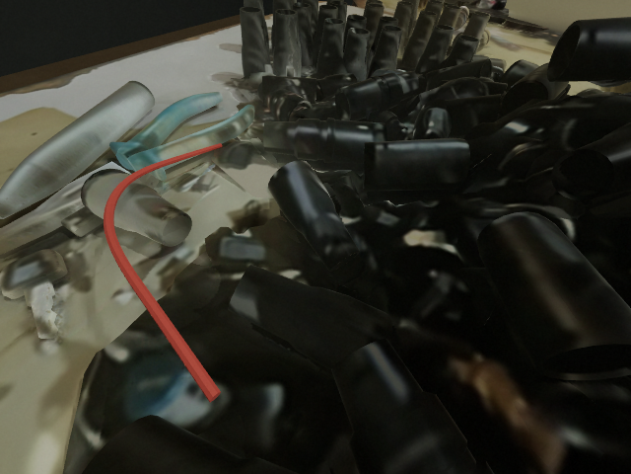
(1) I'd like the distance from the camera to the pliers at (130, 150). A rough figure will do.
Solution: 14 centimetres
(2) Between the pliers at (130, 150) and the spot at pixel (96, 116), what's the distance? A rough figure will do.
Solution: 4 centimetres
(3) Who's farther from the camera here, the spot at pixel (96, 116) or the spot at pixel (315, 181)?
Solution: the spot at pixel (96, 116)
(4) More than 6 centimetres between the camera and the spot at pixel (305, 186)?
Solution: yes
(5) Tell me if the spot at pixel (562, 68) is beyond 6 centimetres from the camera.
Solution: yes
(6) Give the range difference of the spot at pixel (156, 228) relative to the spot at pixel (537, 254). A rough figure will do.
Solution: 4 centimetres
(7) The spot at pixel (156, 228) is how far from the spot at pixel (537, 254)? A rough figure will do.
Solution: 13 centimetres
